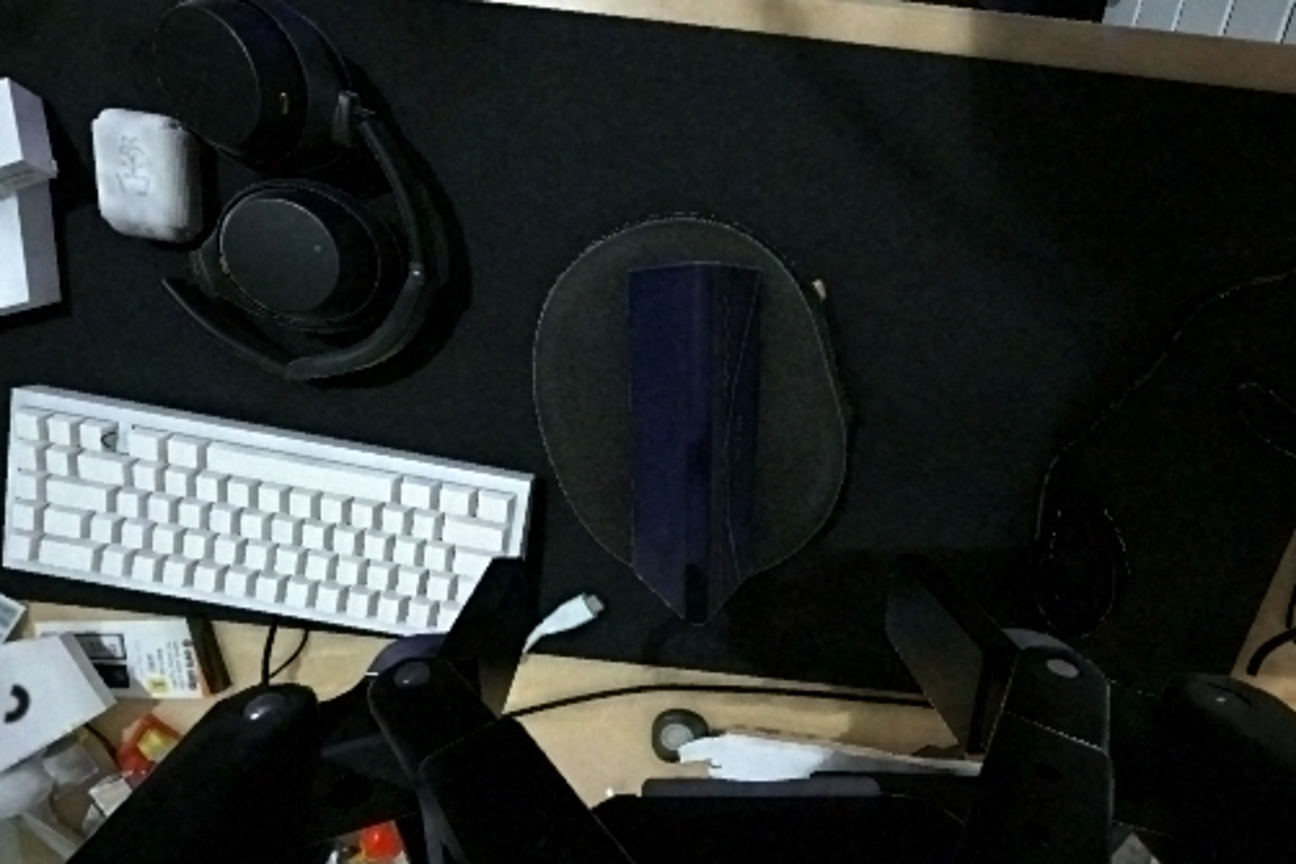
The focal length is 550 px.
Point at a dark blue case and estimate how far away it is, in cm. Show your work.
Position in the image: (673, 516)
Opposite edges: (694, 261), (694, 625)
Apparent size = 625 - 261 = 364 px
Real size ~ 16.2 cm
Depth = focal length * real size / apparent size = 550 * 16.2 / 364 = 24.5 cm
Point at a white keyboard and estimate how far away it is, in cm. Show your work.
Position in the image: (254, 487)
Opposite edges: (245, 607), (277, 429)
Apparent size = sqrt((277 - 245)**2 + (607 - 429)**2) = 181 px
Real size ~ 11.8 cm
Depth = focal length * real size / apparent size = 550 * 11.8 / 181 = 35.9 cm
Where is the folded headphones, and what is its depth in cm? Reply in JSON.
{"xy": [301, 102], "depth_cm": 26.7}
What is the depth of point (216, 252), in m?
0.295
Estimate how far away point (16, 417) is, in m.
0.333
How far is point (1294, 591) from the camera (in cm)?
37.8
